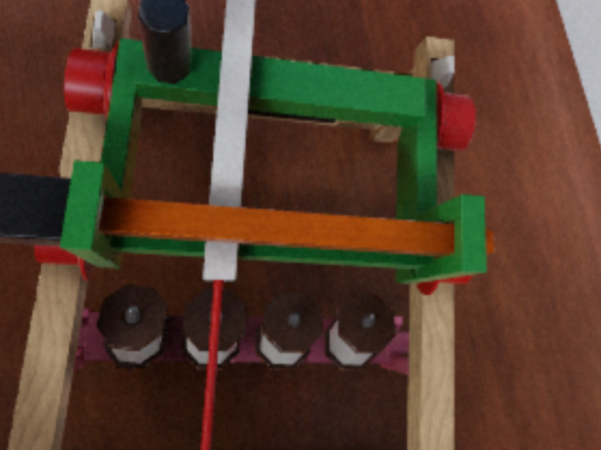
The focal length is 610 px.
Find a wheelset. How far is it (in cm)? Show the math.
Location: (80, 89)
Opposite edges: (83, 111), (93, 49)
Size in the image = √((93 - 83)² + (111 - 49)²) = 63 px
Real size ≈ 2.3 cm
Depth = focal length × real size / size in the image = 610 × 2.3 / 63 = 22.3 cm
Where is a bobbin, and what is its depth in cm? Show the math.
Location: (130, 341)
Opposite edges: (96, 327), (165, 327)
Size in the image = 165 - 96 = 69 px
Real size ≈ 2.5 cm
Depth = focal length × real size / size in the image = 610 × 2.5 / 69 = 22.1 cm
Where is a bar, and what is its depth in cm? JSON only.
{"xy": [190, 218], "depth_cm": 18.3}
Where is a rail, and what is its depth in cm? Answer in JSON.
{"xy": [67, 298], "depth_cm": 21.9}
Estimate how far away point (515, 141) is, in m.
0.397
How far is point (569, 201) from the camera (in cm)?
39.5
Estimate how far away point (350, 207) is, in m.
0.358
